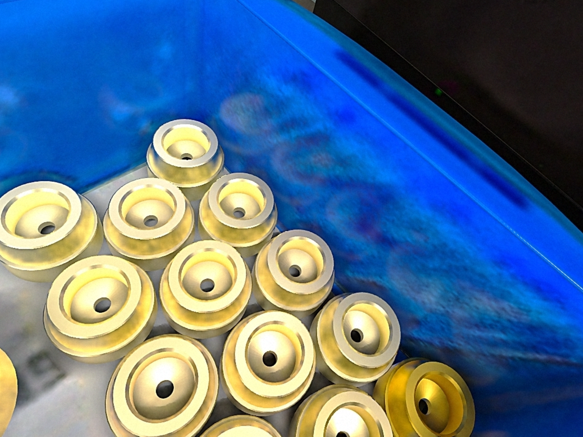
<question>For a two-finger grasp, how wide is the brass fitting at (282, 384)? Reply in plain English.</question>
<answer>Looks like 40 millimeters.</answer>
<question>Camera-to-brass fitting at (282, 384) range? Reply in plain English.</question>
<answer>It's 148 millimeters away.</answer>
